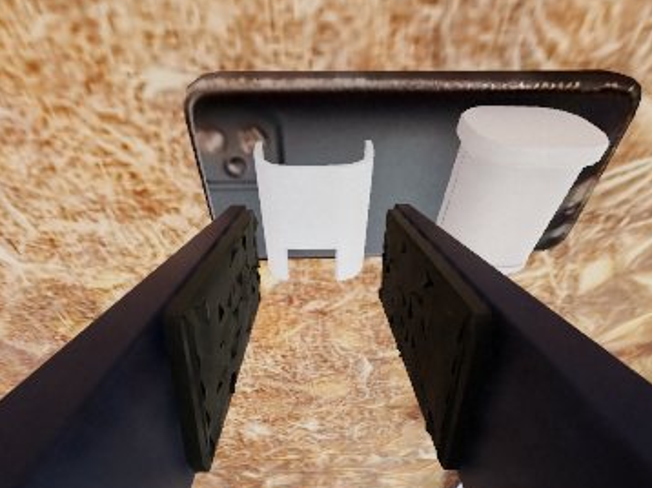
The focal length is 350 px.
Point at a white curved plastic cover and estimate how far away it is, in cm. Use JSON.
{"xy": [301, 210], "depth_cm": 12.7}
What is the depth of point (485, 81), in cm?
12.2
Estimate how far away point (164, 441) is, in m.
0.038
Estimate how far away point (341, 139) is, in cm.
13.4
